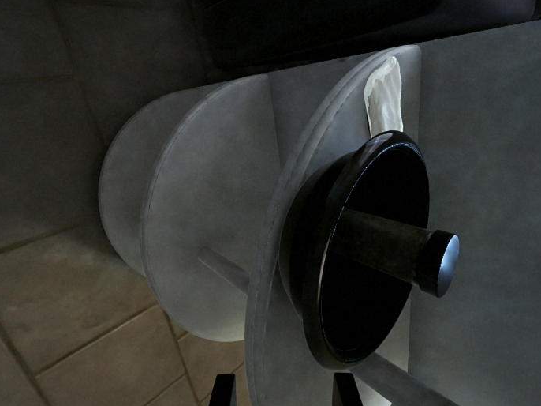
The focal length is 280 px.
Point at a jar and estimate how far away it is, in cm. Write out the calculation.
Pixel: (362, 229)
Opposite edges: (373, 268), (387, 218)
Apparent span = √((387 - 373)² + (268 - 218)²) = 52 px
Actual span ≈ 3.9 cm
Distance = focal length · actual span / apparent span = 280 · 3.9 / 52 = 21.0 cm
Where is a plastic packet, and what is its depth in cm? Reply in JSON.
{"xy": [386, 103], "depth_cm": 25.3}
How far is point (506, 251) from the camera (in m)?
0.320
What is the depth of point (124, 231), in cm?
64.0
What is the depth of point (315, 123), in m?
0.231
